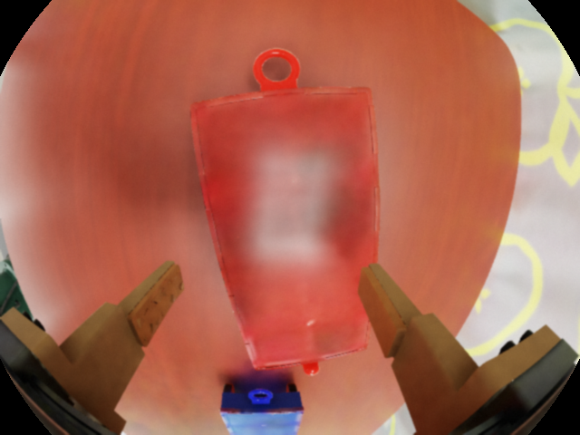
What left-right shift would put the TCP in line with the red carriage located at (294, 188)? (in inches)

right 0.4 inches

fingertips to the spot at pixel (334, 1), forward component along the gripper's pointing direction only? (in inches)

approx. 2.6 inches

The spot at pixel (334, 1), relative to the gripper: left side or right side?

right

to get to the spot at pixel (121, 85), which way does the gripper go and how far on each axis
(in inches)

left 4.0 inches; up 4.0 inches; forward 1.9 inches

Does the spot at pixel (238, 62) lie on the left-hand or right-hand side of the gripper?

left

How far forward of the tool tip is the red carriage located at (294, 188), along the tool axis? (in inches)

approx. 0.6 inches

How far does the TCP still need to travel forward to reach the level of the spot at pixel (238, 62)? (in inches)

approx. 2.3 inches

